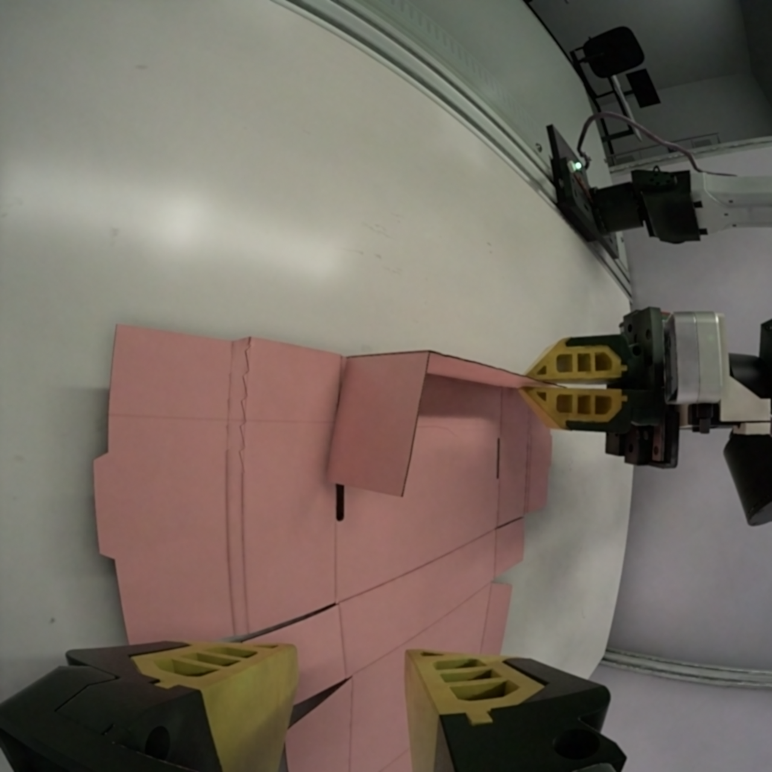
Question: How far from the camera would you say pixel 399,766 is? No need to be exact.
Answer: Its depth is about 0.17m.

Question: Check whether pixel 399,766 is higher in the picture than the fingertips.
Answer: No.

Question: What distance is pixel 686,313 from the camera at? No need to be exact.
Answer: I'd estimate 0.14m.

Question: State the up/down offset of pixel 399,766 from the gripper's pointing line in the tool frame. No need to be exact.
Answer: Target offset 0.15m down.

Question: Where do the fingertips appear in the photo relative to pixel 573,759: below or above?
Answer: The fingertips appear above pixel 573,759 in the photo.

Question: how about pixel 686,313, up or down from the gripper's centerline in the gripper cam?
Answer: That's a move up.

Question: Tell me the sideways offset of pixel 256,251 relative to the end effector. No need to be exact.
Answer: Roughly 0.04m left for pixel 256,251.

